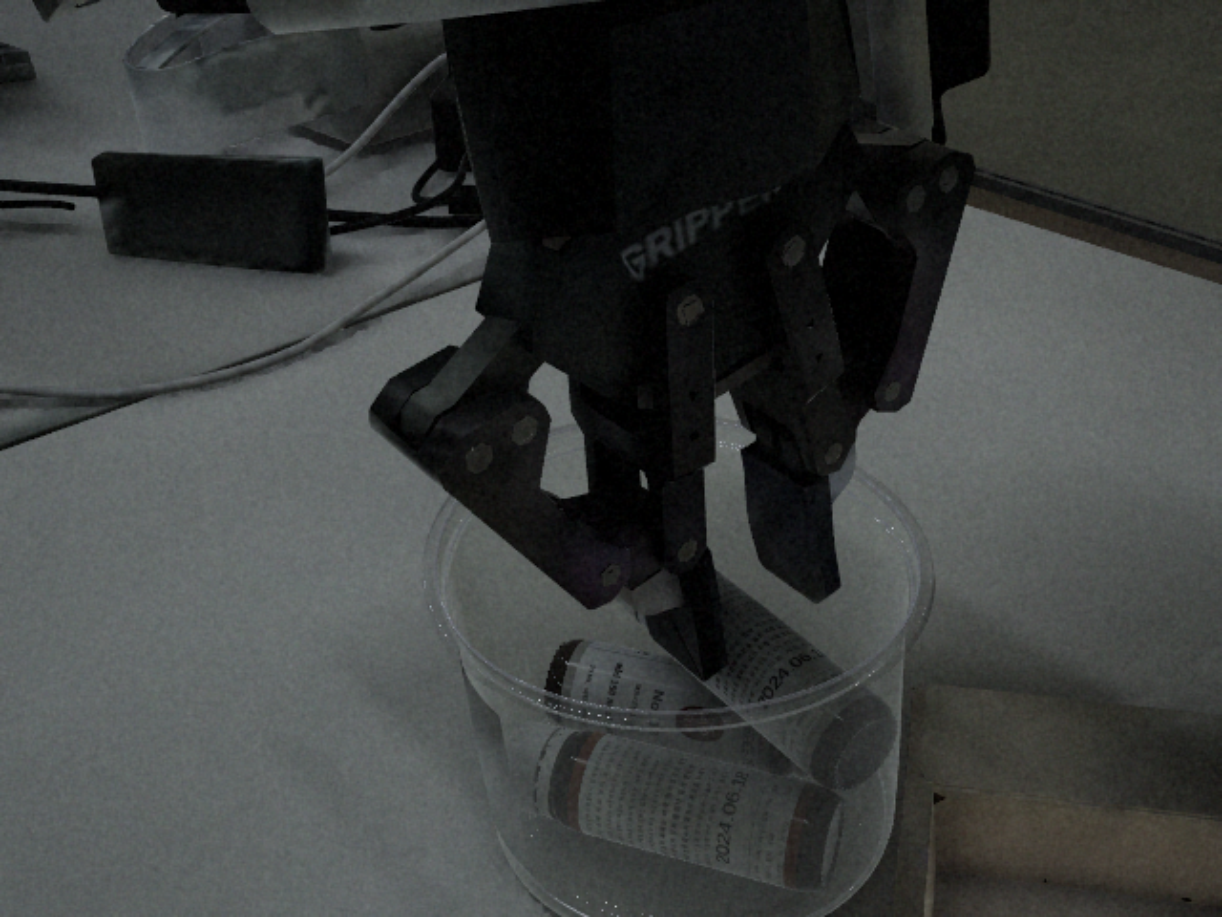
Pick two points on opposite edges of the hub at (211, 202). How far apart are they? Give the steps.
Actual span ≈ 5.2 cm
Edges: (210, 265), (213, 155)
Span in pixels = √((213 − 210)² + (265 − 155)²) = 110 px
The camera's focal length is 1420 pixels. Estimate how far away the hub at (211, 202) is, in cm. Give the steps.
Depth = focal length × actual span / span in pixels = 1420 × 5.2 / 110 = 67.1 cm
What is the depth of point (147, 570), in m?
0.453
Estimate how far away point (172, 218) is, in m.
0.661
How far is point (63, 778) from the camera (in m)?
0.372
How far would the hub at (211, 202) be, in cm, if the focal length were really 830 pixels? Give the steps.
Depth = focal length × actual span / span in pixels = 830 × 5.2 / 110 = 39.2 cm
